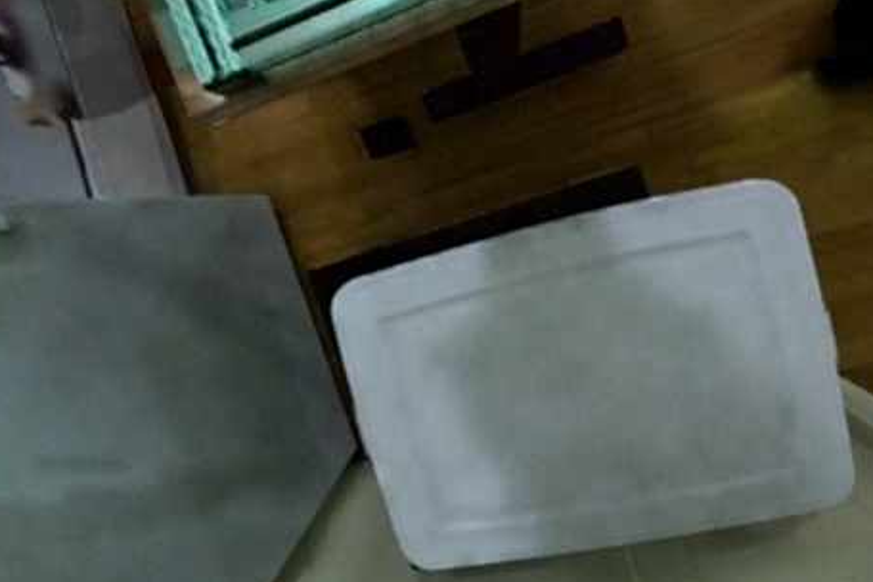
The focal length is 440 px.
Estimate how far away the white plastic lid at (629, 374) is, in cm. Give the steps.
True span ≈ 57.6 cm
Opposite edges: (362, 428), (828, 335)
Span in pixels = sqrt((828 - 362)^2 + (428 - 335)^2) = 475 px
Depth = focal length * true span / span in pixels = 440 * 57.6 / 475 = 53.4 cm
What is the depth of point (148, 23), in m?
1.165
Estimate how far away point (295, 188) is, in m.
1.171
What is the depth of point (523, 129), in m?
1.092
